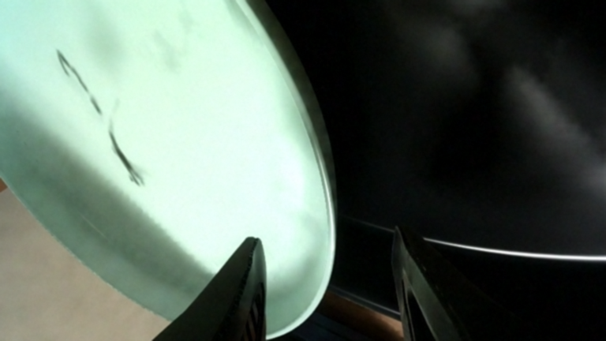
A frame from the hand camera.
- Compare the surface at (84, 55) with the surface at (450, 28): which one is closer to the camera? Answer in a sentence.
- Of the surface at (450, 28) and the surface at (84, 55), the one nearer the lens is the surface at (450, 28).
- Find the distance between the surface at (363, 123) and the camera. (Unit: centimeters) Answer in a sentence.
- Measured from the camera, the surface at (363, 123) is 10.4 cm away.
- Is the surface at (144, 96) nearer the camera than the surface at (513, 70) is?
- Nope
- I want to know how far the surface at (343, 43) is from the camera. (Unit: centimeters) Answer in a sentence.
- Looking through the camera, the surface at (343, 43) is about 9.0 cm away.
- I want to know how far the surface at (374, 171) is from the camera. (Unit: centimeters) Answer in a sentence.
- From the viewpoint of this photo, the surface at (374, 171) is 11.5 cm away.
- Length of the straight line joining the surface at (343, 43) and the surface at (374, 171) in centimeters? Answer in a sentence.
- The actual distance between the surface at (343, 43) and the surface at (374, 171) is close to 4.2 cm.
